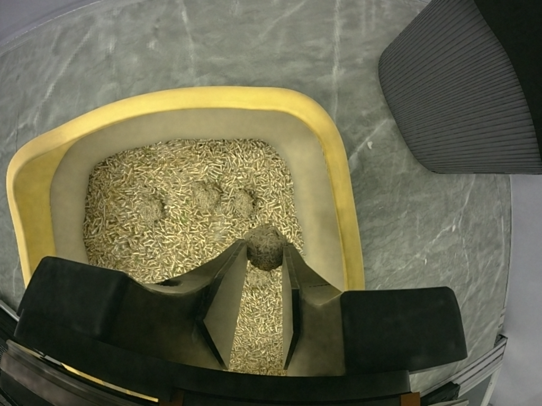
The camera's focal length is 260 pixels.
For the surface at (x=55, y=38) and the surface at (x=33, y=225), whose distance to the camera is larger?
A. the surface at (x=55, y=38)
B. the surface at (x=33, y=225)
A. the surface at (x=55, y=38)
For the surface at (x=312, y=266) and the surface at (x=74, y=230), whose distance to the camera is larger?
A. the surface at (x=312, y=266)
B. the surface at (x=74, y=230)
A. the surface at (x=312, y=266)
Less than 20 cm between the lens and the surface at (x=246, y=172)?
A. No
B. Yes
A. No
